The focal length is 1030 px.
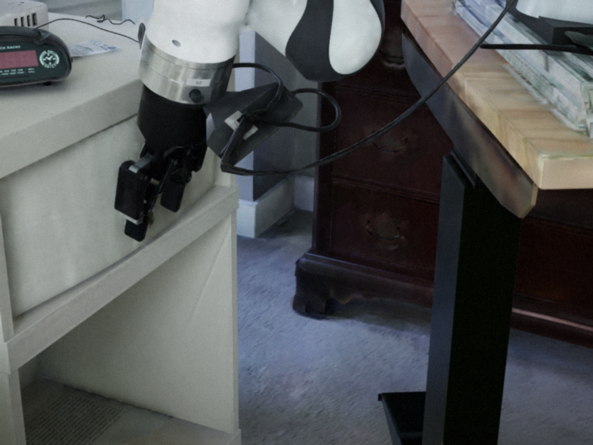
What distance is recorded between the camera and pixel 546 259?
1.793 m

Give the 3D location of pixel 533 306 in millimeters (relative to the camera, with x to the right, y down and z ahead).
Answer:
(424, 150, 1843)

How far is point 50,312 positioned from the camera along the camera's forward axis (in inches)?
39.24

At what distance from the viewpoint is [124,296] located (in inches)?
56.75

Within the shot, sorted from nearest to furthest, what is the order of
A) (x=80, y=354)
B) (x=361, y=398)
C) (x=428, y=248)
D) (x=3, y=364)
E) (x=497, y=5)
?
(x=3, y=364) < (x=497, y=5) < (x=80, y=354) < (x=361, y=398) < (x=428, y=248)

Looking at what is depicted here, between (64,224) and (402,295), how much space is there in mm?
1027

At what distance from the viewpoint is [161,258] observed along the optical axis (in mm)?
1168

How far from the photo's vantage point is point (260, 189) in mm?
2357

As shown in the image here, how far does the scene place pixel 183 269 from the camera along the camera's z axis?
1.378 meters

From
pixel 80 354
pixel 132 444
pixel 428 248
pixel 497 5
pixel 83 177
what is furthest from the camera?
pixel 428 248

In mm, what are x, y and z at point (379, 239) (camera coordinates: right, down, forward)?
(154, 31, 1929)

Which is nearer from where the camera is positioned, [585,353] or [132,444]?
[132,444]

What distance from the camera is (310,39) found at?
0.912 m

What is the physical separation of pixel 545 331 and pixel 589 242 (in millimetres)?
190

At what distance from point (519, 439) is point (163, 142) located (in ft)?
3.039

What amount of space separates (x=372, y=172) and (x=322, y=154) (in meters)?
0.105

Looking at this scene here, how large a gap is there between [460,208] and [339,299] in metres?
0.944

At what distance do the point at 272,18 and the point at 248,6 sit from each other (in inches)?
1.44

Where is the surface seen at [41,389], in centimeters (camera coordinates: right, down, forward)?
(-38.1, 25.0, 154.3)

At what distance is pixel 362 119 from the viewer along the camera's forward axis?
1.848 metres

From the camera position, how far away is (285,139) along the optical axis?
2.432m

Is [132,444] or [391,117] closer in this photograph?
[132,444]

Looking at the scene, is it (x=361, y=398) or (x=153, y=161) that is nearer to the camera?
(x=153, y=161)
